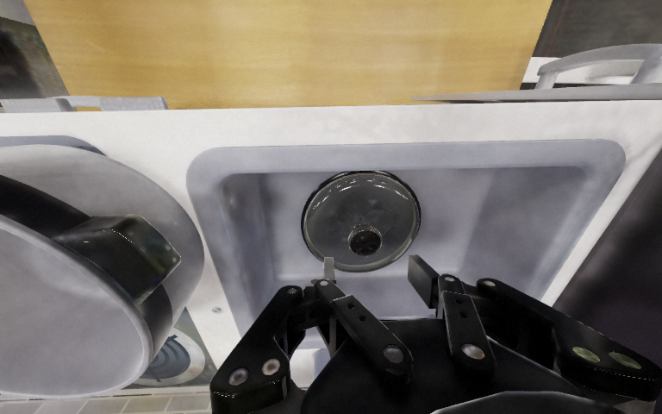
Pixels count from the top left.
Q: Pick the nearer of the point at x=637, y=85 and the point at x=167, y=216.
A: point at x=167, y=216
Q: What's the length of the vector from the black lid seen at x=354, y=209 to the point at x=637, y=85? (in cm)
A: 20.5
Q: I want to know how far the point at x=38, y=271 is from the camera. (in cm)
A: 13.6
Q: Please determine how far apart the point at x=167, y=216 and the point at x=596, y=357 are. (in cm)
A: 18.2
